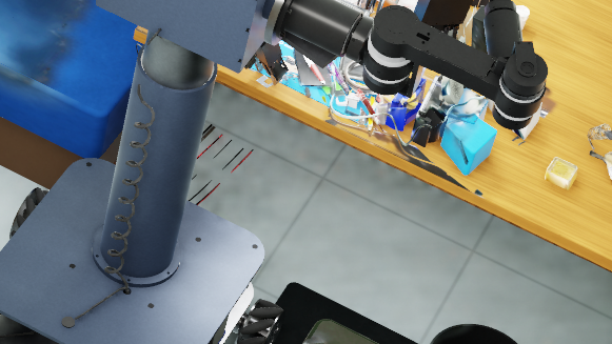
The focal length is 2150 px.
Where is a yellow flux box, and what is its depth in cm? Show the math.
Position in the image: (564, 170)
Edges: (547, 166), (574, 179)
Size in the image = sqrt((574 - 547)^2 + (179 - 166)^2) = 30 px
True size: about 6.5 cm
Depth = focal length * true size / size in the image = 2150 * 6.5 / 30 = 465.8 cm
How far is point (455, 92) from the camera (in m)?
4.459
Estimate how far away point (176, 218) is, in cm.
439.5
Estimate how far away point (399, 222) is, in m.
5.116
